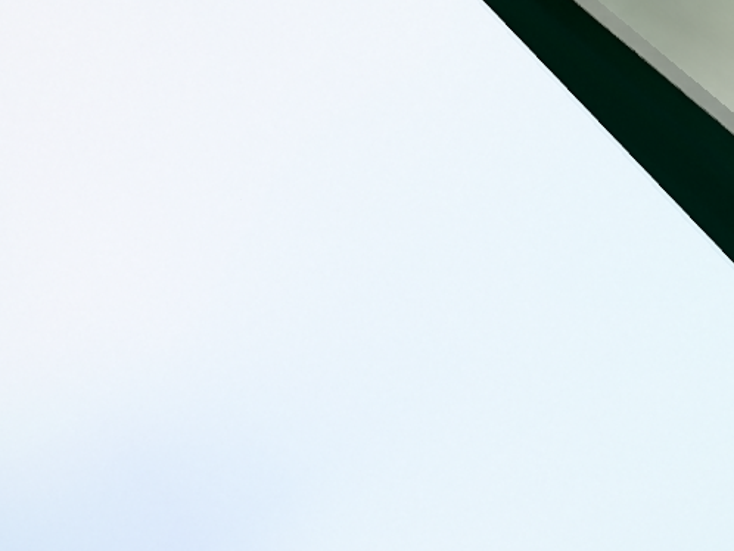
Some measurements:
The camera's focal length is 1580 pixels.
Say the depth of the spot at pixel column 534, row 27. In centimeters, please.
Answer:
approx. 25 cm
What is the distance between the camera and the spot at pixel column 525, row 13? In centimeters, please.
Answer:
approx. 25 cm
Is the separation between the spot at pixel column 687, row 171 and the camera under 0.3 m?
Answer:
yep
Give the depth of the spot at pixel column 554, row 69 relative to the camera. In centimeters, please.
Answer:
approx. 24 cm
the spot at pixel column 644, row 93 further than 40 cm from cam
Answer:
nope
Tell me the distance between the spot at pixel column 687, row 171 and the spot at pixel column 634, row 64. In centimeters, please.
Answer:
approx. 2 cm
